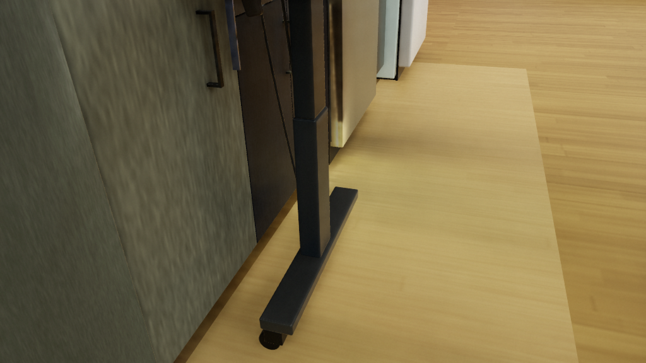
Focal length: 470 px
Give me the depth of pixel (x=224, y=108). 96cm
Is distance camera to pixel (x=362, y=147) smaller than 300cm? yes
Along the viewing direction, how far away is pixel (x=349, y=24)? 163cm
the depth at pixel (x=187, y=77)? 83cm
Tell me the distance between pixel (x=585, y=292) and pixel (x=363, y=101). 113cm
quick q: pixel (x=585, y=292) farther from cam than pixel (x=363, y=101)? no
